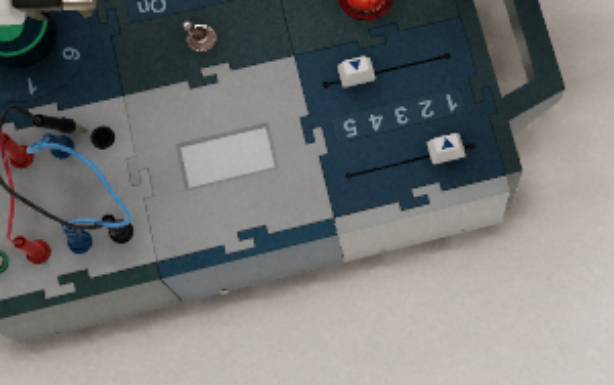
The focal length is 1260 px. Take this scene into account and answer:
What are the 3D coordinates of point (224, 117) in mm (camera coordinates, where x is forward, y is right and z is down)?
(731, -47, -43)

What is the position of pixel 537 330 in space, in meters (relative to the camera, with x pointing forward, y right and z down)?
(0.765, 0.140, 0.085)

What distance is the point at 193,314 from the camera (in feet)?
2.58

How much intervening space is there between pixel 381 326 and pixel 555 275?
0.11 meters

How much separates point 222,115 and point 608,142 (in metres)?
0.25

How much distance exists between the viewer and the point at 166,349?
781 mm

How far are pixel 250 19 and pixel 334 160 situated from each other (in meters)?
0.10

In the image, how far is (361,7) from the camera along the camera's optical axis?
0.73 m

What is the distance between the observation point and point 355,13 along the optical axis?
2.418ft

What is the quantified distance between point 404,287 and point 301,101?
13.6 centimetres

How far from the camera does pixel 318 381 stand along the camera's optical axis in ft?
2.52

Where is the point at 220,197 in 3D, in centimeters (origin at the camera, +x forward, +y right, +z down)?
(71.9, -4.8, 0.3)

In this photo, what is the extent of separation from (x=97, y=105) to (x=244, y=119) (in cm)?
8.5

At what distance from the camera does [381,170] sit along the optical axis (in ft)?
2.35

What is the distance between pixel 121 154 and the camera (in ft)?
2.39

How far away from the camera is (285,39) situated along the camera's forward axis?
0.74 m

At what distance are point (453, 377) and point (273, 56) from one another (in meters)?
0.22

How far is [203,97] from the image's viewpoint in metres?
0.73
